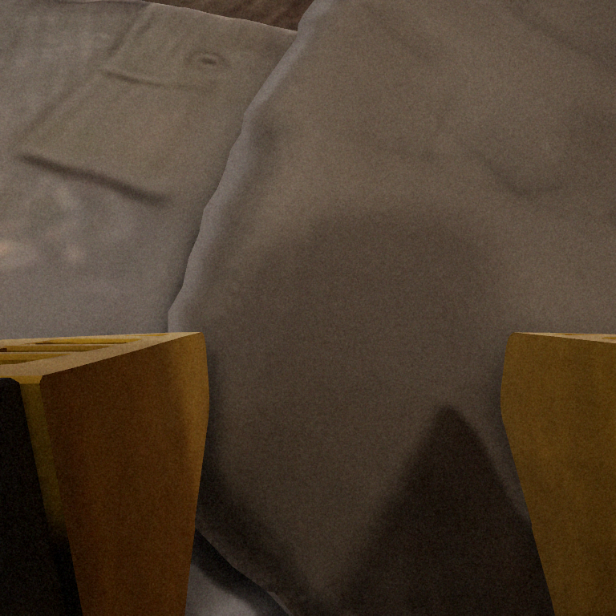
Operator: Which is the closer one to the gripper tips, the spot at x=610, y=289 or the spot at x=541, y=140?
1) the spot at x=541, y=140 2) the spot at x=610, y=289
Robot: 2
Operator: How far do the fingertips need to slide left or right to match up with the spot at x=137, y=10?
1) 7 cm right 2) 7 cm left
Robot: 2
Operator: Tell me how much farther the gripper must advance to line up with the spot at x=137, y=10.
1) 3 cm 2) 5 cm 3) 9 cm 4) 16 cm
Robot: 4
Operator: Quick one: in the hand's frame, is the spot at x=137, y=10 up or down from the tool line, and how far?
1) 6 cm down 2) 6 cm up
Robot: 2
